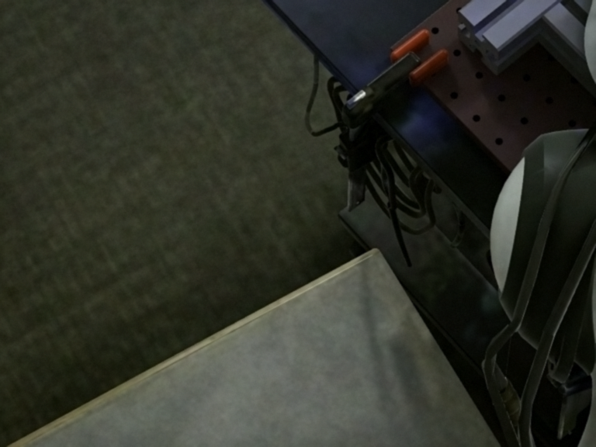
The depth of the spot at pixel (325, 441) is 1.72 meters.
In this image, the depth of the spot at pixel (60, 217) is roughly 2.30 meters.
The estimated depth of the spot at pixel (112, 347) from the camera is 2.23 meters.
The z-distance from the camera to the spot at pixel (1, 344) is 2.24 meters.
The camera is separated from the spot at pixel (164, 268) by 2.26 meters.
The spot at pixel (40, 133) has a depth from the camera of 2.34 meters.
